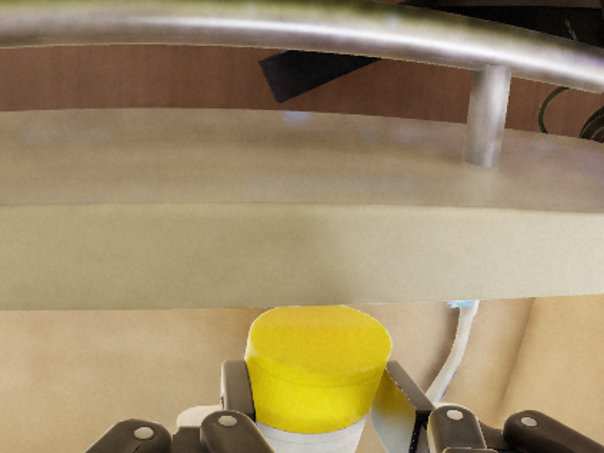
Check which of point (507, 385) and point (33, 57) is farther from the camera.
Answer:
point (33, 57)
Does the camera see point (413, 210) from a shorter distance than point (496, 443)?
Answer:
yep
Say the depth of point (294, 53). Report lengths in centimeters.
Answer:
78.5
